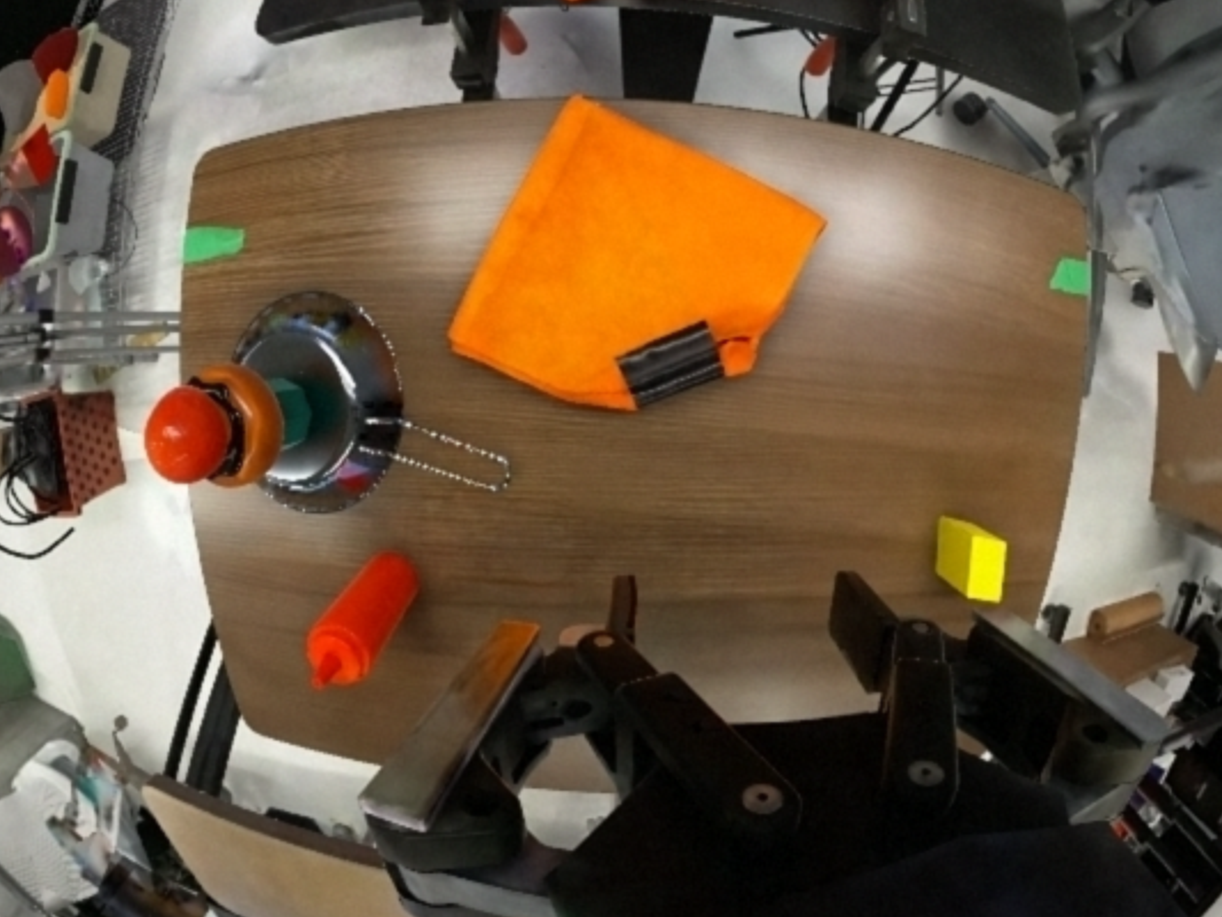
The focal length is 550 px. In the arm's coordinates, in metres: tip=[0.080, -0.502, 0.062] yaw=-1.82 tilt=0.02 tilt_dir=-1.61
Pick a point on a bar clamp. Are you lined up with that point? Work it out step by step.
Bar clamp: pixel (441, 1)
Where the gripper would land: (688, 487)
Offset right in the picture ≈ -0.137 m
Offset up in the picture ≈ 0.277 m
Picture right, in the arm's axes = (cos(yaw), sin(yaw)) = (cos(-1.82), sin(-1.82)) = (-0.247, -0.969)
Picture up, in the arm's axes = (-sin(yaw), cos(yaw)) = (0.969, -0.247)
Move = offset right × picture right + offset up × picture up = -0.137 × (-0.247, -0.969) + 0.277 × (0.969, -0.247) = (0.302, 0.064) m
Target = tip + move = (0.080, -0.502) + (0.302, 0.064) = (0.382, -0.438) m
Distance to move = √(0.302² + 0.064²) = 0.309 m
Lined up (within 0.02 m)? 0.309 ≥ 0.02, so no
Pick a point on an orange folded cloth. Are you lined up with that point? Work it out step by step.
Orange folded cloth: pixel (677, 241)
Where the gripper would land: (688, 487)
Offset right in the picture ≈ -0.009 m
Offset up in the picture ≈ 0.129 m
Picture right, in the arm's axes = (cos(yaw), sin(yaw)) = (cos(-1.82), sin(-1.82)) = (-0.247, -0.969)
Picture up, in the arm's axes = (-sin(yaw), cos(yaw)) = (0.969, -0.247)
Move = offset right × picture right + offset up × picture up = -0.009 × (-0.247, -0.969) + 0.129 × (0.969, -0.247) = (0.127, -0.023) m
Target = tip + move = (0.080, -0.502) + (0.127, -0.023) = (0.207, -0.525) m
Distance to move = √(0.127² + (-0.023)²) = 0.129 m
Lined up (within 0.02 m)? 0.129 ≥ 0.02, so no
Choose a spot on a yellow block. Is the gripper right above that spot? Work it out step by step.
Yellow block: pixel (968, 562)
Where the gripper would land: (688, 487)
Offset right in the picture ≈ 0.163 m
Offset up in the picture ≈ -0.038 m
Picture right, in the arm's axes = (cos(yaw), sin(yaw)) = (cos(-1.82), sin(-1.82)) = (-0.247, -0.969)
Picture up, in the arm's axes = (-sin(yaw), cos(yaw)) = (0.969, -0.247)
Move = offset right × picture right + offset up × picture up = 0.163 × (-0.247, -0.969) + (-0.038) × (0.969, -0.247) = (-0.077, -0.149) m
Target = tip + move = (0.080, -0.502) + (-0.077, -0.149) = (0.003, -0.651) m
Distance to move = √((-0.077)² + (-0.149)²) = 0.168 m
Lined up (within 0.02 m)? 0.168 ≥ 0.02, so no
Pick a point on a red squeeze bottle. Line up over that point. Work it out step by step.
Red squeeze bottle: pixel (356, 617)
Where the gripper would land: (688, 487)
Offset right in the picture ≈ -0.164 m
Offset up in the picture ≈ -0.047 m
Picture right, in the arm's axes = (cos(yaw), sin(yaw)) = (cos(-1.82), sin(-1.82)) = (-0.247, -0.969)
Picture up, in the arm's axes = (-sin(yaw), cos(yaw)) = (0.969, -0.247)
Move = offset right × picture right + offset up × picture up = -0.164 × (-0.247, -0.969) + (-0.047) × (0.969, -0.247) = (-0.005, 0.171) m
Target = tip + move = (0.080, -0.502) + (-0.005, 0.171) = (0.075, -0.331) m
Distance to move = √((-0.005)² + 0.171²) = 0.171 m
Lined up to begin with (within 0.02 m)? 0.171 ≥ 0.02, so no
